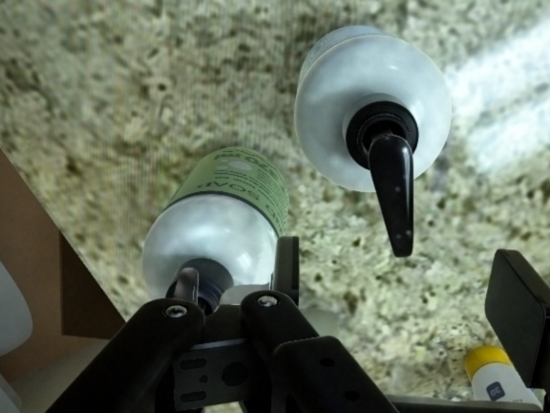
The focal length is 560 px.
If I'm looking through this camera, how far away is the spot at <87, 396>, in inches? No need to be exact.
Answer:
The spot at <87, 396> sits about 4in away.
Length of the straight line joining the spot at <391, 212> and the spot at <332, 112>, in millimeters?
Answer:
Somewhere around 64mm.
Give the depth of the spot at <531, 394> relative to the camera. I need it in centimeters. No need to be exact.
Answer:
That's 35cm.
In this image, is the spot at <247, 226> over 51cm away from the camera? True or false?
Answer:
False.
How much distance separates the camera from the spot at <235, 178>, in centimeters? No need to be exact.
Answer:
Roughly 29cm from the viewpoint.
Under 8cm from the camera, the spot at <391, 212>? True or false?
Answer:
False.
